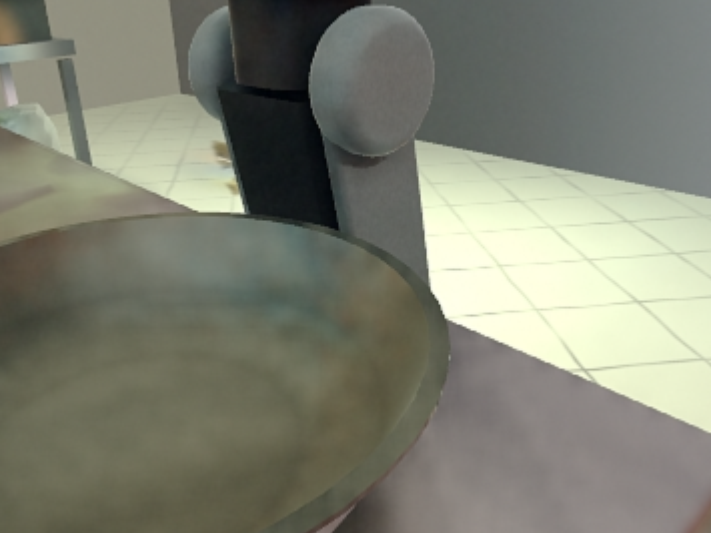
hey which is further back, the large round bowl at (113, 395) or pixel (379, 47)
pixel (379, 47)
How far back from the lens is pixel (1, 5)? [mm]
1786
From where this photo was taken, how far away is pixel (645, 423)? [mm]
281
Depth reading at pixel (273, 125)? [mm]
667
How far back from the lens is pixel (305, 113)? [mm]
626
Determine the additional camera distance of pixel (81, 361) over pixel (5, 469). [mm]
65
